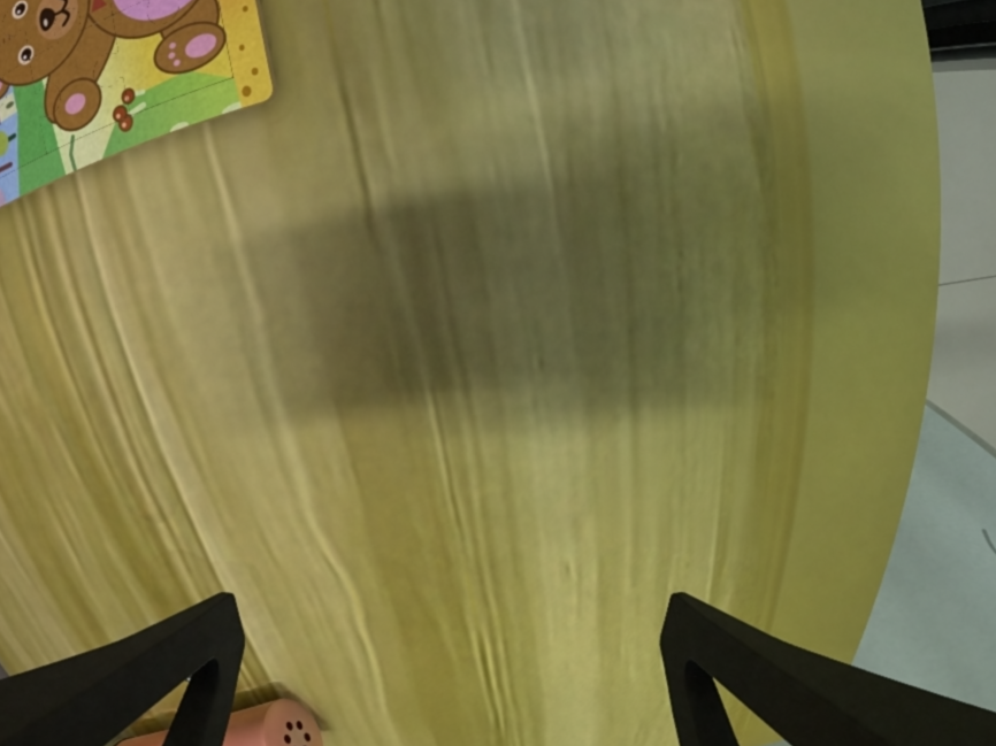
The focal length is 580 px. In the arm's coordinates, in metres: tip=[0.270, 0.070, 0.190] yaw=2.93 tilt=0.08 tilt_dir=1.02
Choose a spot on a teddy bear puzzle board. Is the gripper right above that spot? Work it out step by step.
Teddy bear puzzle board: pixel (242, 28)
Where the gripper would land: (461, 403)
Error right in the image ≈ -0.070 m
Error up in the image ≈ 0.137 m
Image right, in the arm's axes = (cos(yaw), sin(yaw)) = (cos(2.93), sin(2.93)) = (-0.978, 0.210)
Image up, in the arm's axes = (-sin(yaw), cos(yaw)) = (-0.210, -0.978)
Move = error right × image right + error up × image up = -0.070 × (-0.978, 0.210) + 0.137 × (-0.210, -0.978) = (0.040, -0.149) m
New position = tip + move = (0.270, 0.070) + (0.040, -0.149) = (0.310, -0.079) m
Length of the move = √(0.040² + (-0.149)²) = 0.154 m
Lined up (within 0.02 m)? 0.154 ≥ 0.02, so no
